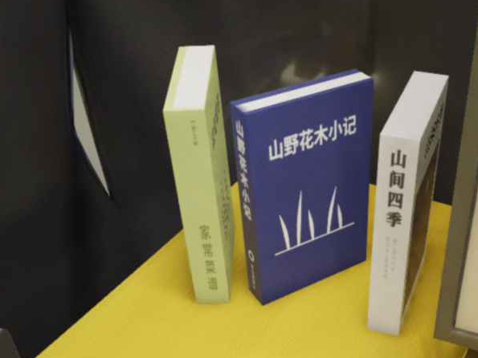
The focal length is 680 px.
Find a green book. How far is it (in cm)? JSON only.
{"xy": [206, 156], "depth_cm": 69.8}
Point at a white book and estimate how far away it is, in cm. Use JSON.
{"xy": [413, 206], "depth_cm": 67.4}
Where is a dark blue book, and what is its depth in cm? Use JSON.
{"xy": [289, 182], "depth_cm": 74.6}
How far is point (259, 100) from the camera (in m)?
0.691
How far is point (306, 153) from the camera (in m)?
0.737
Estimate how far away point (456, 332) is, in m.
0.617
